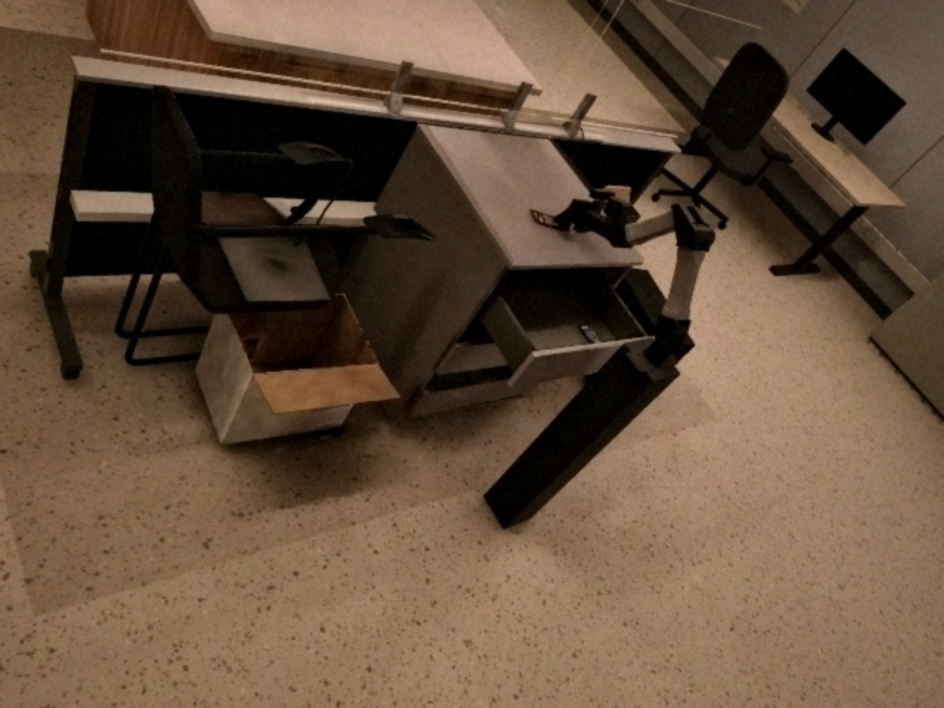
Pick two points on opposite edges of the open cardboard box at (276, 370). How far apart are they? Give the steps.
Physical size ≈ 56.0 cm
Edges: (199, 384), (374, 354)
Size in pixels = √((374 - 199)² + (384 - 354)²) = 178 px
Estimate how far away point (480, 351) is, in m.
2.48
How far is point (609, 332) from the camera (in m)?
2.60
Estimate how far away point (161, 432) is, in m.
2.27
